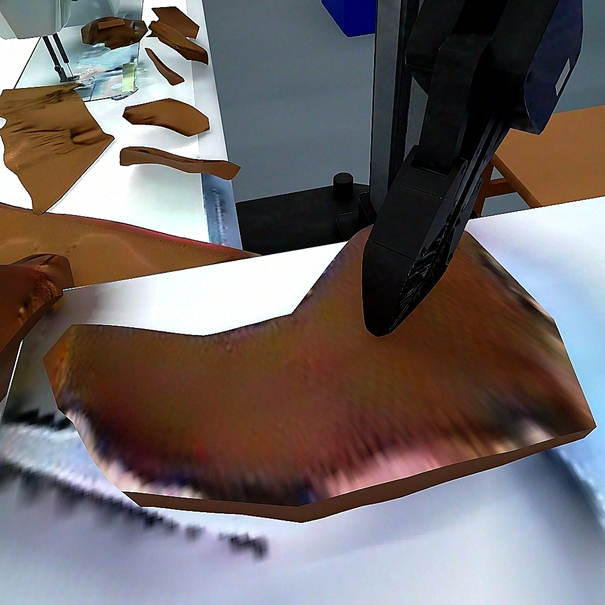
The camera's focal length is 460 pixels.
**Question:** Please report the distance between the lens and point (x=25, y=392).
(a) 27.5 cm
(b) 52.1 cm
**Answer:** (a)

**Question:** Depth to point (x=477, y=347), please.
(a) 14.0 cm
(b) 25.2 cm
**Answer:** (b)

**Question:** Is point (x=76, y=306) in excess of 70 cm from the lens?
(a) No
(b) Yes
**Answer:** (a)

